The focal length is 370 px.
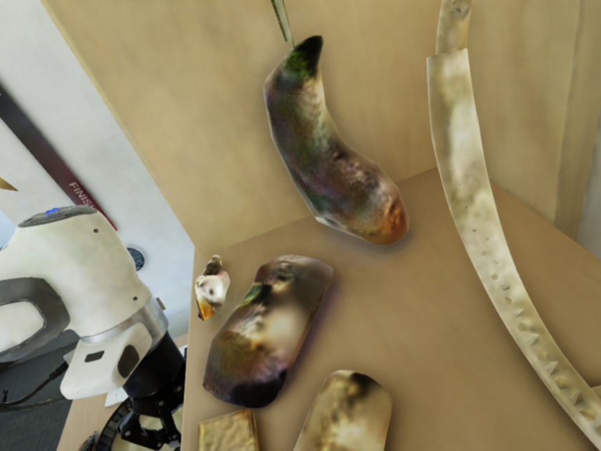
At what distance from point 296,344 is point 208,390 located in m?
0.05

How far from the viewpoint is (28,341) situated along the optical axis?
36.0 centimetres

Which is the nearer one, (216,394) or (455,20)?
(455,20)

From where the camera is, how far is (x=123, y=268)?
0.40m

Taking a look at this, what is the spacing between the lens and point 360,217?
0.23 meters

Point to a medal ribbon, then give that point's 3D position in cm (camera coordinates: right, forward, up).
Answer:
(20, 124), at (-51.5, 67.9, 18.6)

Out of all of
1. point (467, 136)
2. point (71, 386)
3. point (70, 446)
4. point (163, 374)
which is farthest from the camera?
point (70, 446)

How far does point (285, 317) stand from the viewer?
201mm

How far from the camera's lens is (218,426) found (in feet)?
0.57

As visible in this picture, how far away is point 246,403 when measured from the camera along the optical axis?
7.26 inches

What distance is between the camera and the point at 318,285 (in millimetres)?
214

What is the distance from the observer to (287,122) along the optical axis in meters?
0.22

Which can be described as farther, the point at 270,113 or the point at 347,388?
the point at 270,113

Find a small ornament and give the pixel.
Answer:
[207, 285]

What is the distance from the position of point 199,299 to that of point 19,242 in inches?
9.73

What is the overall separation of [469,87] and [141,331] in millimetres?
390

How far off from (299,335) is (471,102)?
0.468ft

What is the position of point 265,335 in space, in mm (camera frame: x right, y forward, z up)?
(-18, 194, -57)

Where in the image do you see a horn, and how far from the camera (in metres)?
[378,205], 0.221 metres

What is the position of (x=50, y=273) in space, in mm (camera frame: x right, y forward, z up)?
(-248, 366, -48)
